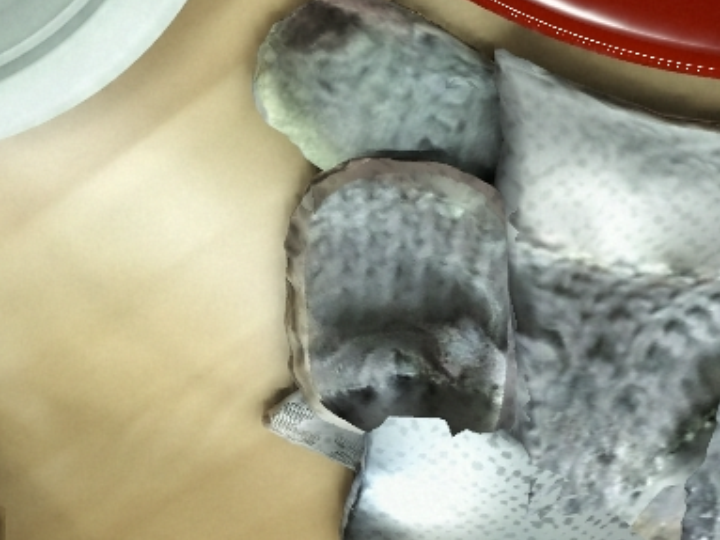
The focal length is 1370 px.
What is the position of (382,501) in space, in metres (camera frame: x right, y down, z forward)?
(0.006, 0.056, 0.334)

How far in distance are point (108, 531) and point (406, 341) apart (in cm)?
10.8

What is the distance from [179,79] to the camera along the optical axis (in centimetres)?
27.5

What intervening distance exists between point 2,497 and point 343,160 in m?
0.14

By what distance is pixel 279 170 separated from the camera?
0.29 m

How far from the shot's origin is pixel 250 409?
1.083 ft

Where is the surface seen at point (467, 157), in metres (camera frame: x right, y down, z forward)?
(0.022, -0.023, 0.278)

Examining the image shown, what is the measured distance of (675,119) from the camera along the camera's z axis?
26.7 cm

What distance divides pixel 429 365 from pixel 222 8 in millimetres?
91

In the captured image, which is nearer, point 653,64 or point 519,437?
point 653,64

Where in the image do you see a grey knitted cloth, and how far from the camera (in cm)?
[625,247], 28.3 cm

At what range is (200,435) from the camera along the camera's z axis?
33.6 centimetres

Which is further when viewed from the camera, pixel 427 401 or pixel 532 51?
pixel 427 401

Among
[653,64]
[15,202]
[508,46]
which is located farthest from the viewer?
[15,202]

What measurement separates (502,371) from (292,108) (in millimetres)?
77

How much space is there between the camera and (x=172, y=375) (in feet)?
1.06

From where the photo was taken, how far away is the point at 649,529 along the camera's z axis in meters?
0.34

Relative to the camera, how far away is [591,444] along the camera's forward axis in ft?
1.03
